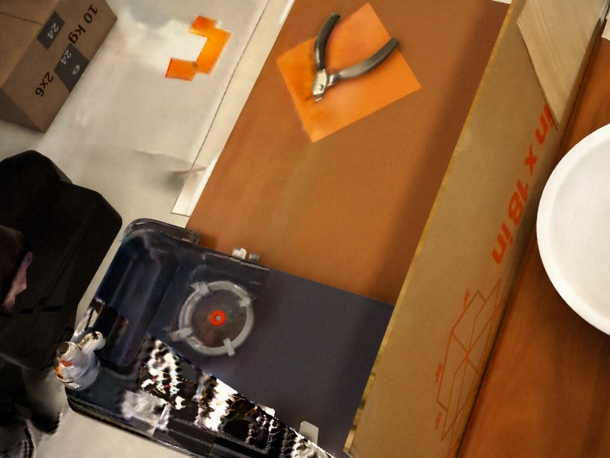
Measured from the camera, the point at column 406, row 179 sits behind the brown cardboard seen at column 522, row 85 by 222mm.
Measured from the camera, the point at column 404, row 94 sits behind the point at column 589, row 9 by 168mm.
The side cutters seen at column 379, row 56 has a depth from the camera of 1114mm.
